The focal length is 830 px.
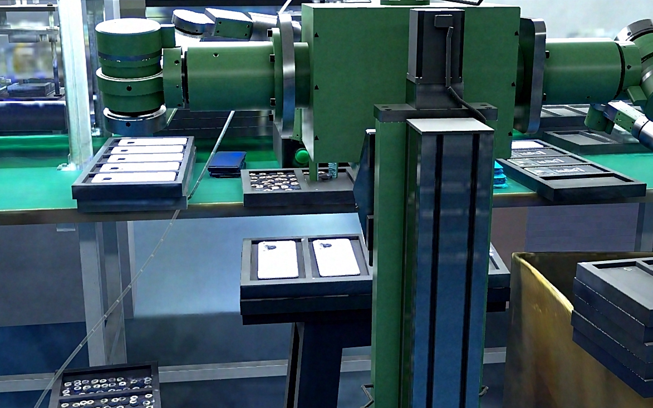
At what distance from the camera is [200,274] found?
3.501 m

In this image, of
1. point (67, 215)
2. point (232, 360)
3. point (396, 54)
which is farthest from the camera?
point (232, 360)

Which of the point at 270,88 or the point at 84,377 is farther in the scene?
the point at 84,377

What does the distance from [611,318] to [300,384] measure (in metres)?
0.563

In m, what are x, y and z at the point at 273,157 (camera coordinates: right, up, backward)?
(-0.134, 0.119, -2.111)

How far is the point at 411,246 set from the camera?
3.139ft

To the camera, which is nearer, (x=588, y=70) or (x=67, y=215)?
(x=588, y=70)

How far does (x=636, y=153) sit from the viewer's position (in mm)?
2143

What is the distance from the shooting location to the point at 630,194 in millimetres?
1722

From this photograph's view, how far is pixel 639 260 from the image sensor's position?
55.38 inches

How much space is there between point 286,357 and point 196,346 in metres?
0.321

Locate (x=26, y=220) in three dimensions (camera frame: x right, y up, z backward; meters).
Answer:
(-0.590, -0.032, -1.626)

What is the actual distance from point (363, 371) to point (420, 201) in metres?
1.819

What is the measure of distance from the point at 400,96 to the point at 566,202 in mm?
814

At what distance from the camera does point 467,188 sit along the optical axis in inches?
35.99

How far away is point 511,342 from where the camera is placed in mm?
1799

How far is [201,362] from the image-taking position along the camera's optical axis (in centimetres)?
270.9
